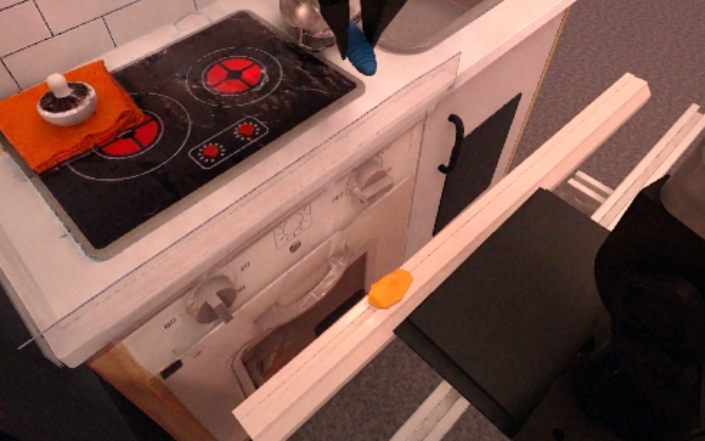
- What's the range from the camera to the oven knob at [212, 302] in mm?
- 376 millimeters, roughly.
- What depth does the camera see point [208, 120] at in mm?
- Its depth is about 427 millimeters.
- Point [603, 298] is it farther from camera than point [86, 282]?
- no
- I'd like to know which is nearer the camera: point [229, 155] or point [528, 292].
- Point [528, 292], I think.
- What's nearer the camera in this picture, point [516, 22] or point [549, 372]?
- Point [549, 372] sits closer.
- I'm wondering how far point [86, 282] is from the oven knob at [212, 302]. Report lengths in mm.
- Best guess: 89 millimeters.
